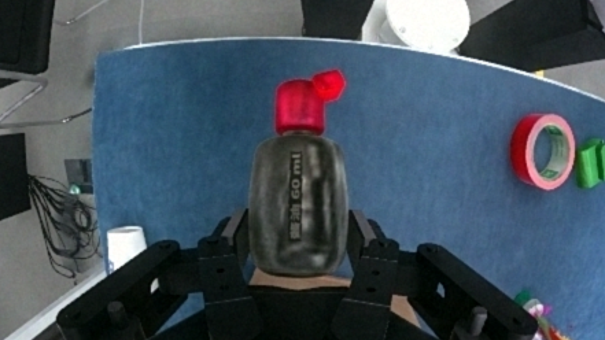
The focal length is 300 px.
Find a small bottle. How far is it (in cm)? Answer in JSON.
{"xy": [310, 246], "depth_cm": 13.6}
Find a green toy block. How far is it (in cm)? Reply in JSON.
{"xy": [585, 163], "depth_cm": 31.2}
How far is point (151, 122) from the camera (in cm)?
37.5
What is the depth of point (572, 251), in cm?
36.1
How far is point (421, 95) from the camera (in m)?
0.342
